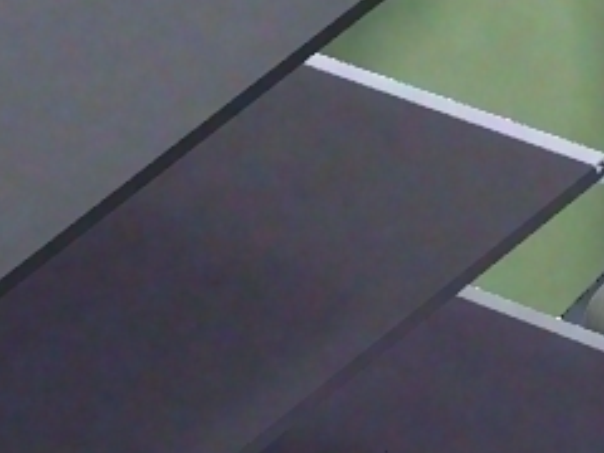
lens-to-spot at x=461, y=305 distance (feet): 10.4
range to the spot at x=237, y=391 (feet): 9.4
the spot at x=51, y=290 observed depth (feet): 10.0
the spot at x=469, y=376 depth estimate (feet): 10.2
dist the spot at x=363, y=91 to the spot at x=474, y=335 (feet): 0.5
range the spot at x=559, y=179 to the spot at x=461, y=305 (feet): 0.9
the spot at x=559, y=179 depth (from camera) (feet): 9.6
